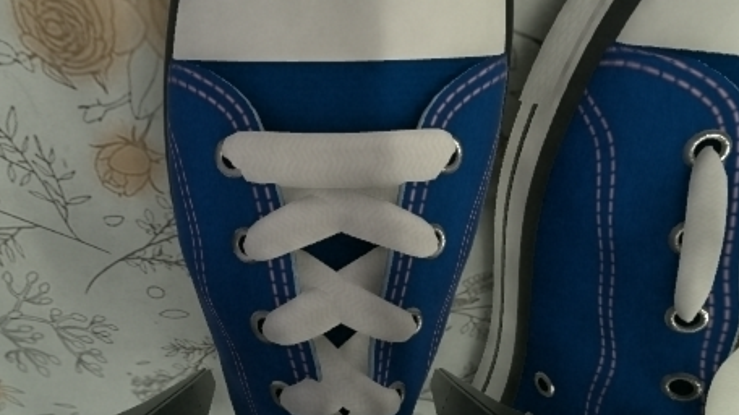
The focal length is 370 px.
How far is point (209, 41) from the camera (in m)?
0.074
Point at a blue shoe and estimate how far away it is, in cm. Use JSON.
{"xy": [365, 179], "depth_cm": 7.4}
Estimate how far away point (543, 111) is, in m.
0.097
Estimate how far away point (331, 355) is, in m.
0.082
